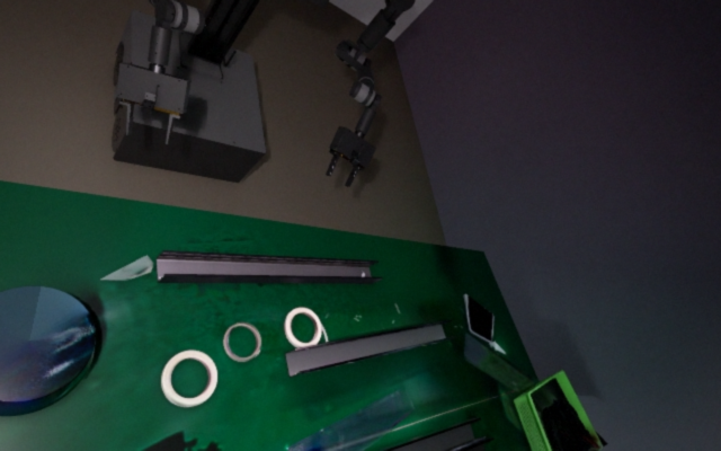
**Question:** Checking: how far is the green plastic basket at pixel [539, 436] from my camera right now? Round it.
**Answer:** Approx. 1.43 m.

**Question:** Need the farther of the translucent sheet at pixel [497, 362] and the translucent pointed scrap at pixel [136, 268] from the camera.
**Answer:** The translucent sheet.

**Question:** Need depth of the long dark channel at pixel [222, 268] from the camera. Round it.
**Answer:** Approx. 1.03 m.

**Question:** Judging from the image, how far is the long translucent plastic strip at pixel [346, 433] from the translucent pointed scrap at pixel [136, 268]? Round it.
**Answer:** Approx. 0.61 m.

**Question:** Find the distance between the translucent sheet at pixel [497, 362] and the long dark channel at pixel [222, 268]. Round it.
**Answer:** Approx. 1.03 m.

**Question:** How much distance separates the camera from the long translucent plastic strip at pixel [346, 433]? Round it.
**Answer:** Approx. 1.05 m.

